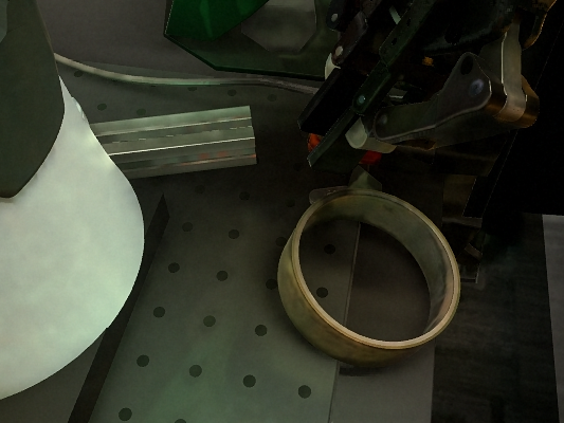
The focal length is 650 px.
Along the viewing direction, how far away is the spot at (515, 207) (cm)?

That's 137.2 centimetres.

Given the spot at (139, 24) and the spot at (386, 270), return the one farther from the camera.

The spot at (139, 24) sits farther back.

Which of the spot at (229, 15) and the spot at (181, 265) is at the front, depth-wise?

The spot at (181, 265) is in front.

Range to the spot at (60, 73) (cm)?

41.2 centimetres or so.

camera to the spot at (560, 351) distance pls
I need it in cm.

I'd say 120.7 centimetres.

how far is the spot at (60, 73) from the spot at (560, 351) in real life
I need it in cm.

108.6 centimetres

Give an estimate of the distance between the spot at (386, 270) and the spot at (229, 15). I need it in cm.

Looks like 19.5 centimetres.

